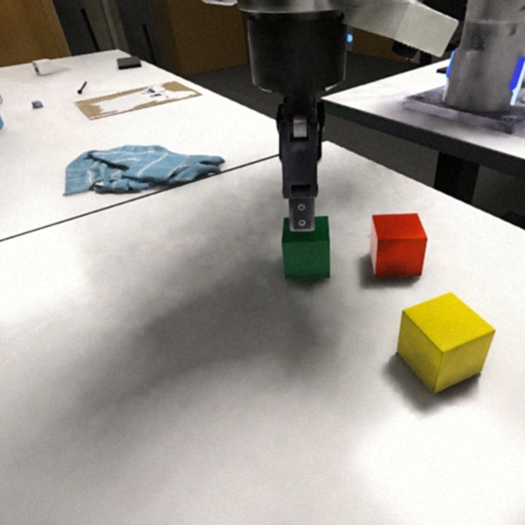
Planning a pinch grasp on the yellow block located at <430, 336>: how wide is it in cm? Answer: 7
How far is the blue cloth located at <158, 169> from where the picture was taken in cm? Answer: 65
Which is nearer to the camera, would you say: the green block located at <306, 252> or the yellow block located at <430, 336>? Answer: yellow block
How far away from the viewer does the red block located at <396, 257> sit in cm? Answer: 42
